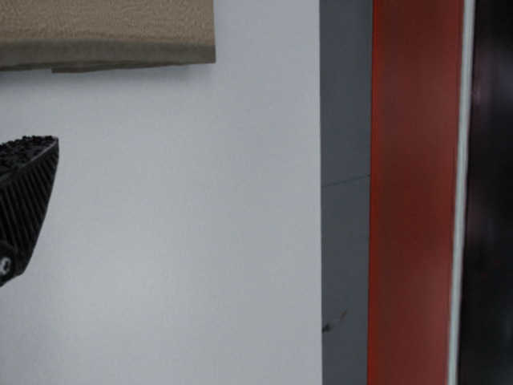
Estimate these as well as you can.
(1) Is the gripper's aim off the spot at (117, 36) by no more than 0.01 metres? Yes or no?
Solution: no
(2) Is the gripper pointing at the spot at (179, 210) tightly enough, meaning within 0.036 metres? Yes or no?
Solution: no
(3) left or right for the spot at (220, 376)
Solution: right
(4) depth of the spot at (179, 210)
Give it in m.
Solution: roughly 0.387 metres
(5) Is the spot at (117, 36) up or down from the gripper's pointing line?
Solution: up
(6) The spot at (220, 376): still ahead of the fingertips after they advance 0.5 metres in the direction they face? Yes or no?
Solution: no
